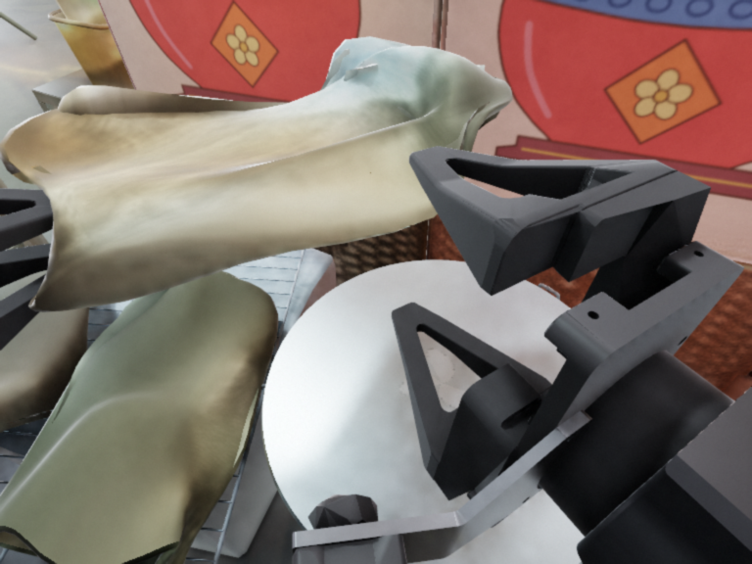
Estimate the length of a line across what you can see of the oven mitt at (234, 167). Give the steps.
Real size ≈ 20.9 cm
Endpoints: (51, 203), (494, 118)
Size in the image = √((494 − 51)² + (203 − 118)²) = 451 px
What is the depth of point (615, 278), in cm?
13.4
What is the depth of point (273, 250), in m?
0.203
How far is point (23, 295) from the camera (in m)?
0.178
